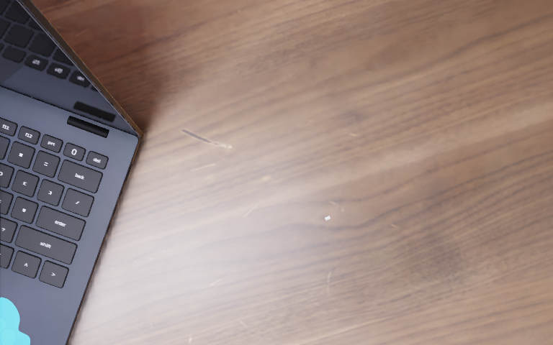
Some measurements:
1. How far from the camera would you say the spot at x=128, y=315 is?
About 14.6 in from the camera.
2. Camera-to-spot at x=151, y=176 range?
The depth is 14.4 in.
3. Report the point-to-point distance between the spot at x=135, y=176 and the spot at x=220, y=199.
2.5 in or so.
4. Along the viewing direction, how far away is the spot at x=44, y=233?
I'd estimate 14.0 in.
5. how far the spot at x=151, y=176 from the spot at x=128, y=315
roughly 4.1 in
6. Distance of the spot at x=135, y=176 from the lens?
Around 14.4 in.
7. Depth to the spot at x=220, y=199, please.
It's 14.5 in away.
